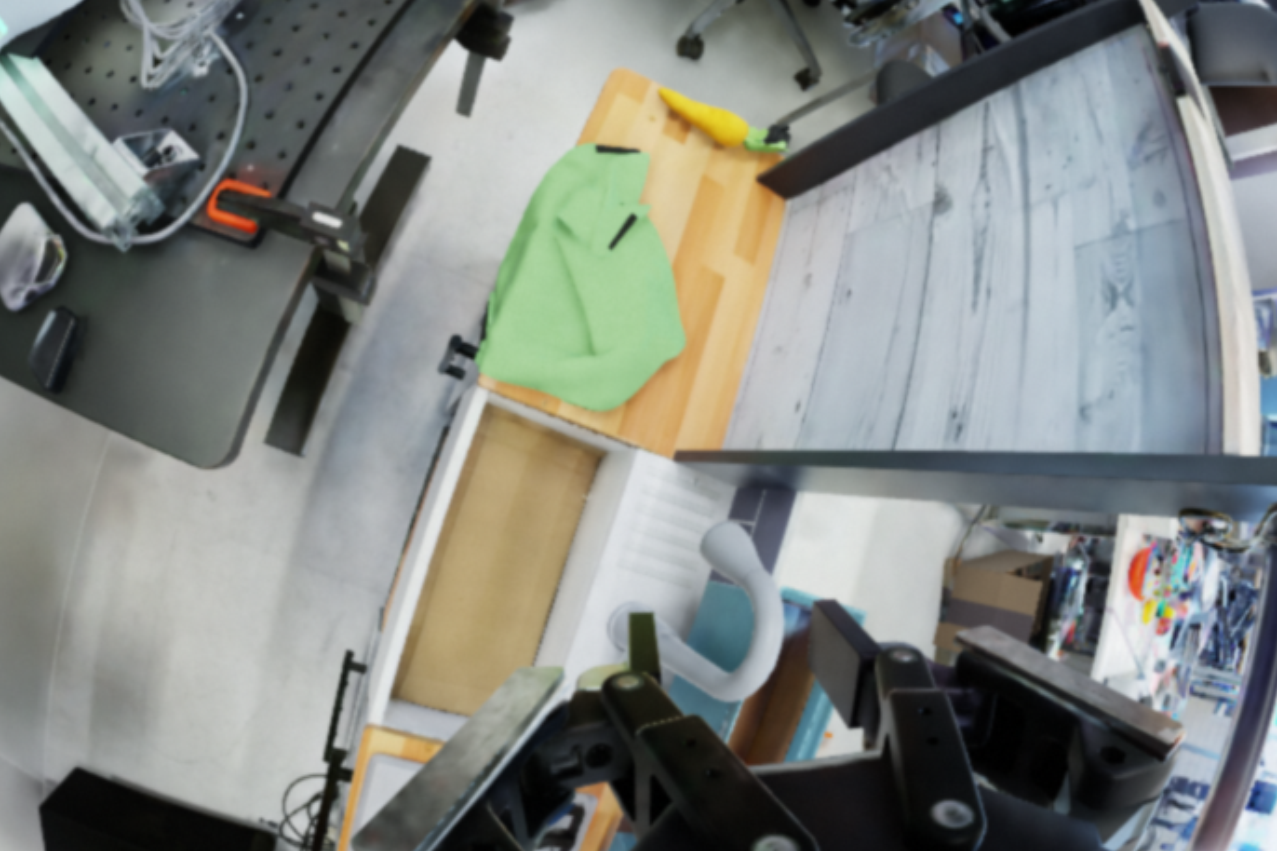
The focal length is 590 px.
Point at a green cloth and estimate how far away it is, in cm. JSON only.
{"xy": [592, 324], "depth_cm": 52.3}
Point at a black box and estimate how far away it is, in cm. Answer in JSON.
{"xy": [110, 837], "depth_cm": 64.1}
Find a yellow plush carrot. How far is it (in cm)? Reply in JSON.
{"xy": [691, 110], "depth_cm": 54.2}
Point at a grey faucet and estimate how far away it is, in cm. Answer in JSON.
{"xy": [736, 563], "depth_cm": 39.6}
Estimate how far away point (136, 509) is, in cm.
84.0
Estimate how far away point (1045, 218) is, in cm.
28.0
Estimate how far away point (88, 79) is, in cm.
24.1
